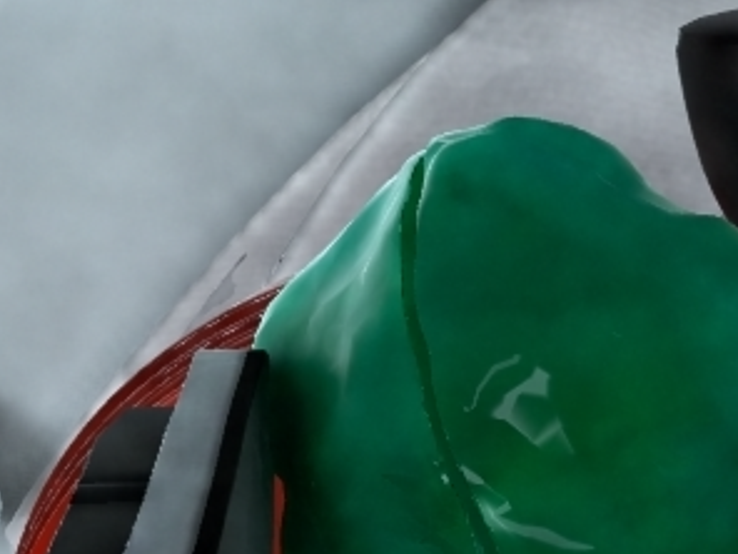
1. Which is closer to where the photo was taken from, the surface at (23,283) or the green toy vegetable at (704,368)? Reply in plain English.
Measured from the camera, the closer of the surface at (23,283) and the green toy vegetable at (704,368) is the green toy vegetable at (704,368).
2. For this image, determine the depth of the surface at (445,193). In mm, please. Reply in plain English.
The surface at (445,193) sits 115 mm from the camera.
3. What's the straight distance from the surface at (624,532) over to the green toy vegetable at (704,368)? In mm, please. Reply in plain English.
Measured in 3D, the distance from the surface at (624,532) to the green toy vegetable at (704,368) is 14 mm.
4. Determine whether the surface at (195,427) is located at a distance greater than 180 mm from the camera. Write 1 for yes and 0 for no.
0
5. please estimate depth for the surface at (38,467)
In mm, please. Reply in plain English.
The camera is separated from the surface at (38,467) by 321 mm.
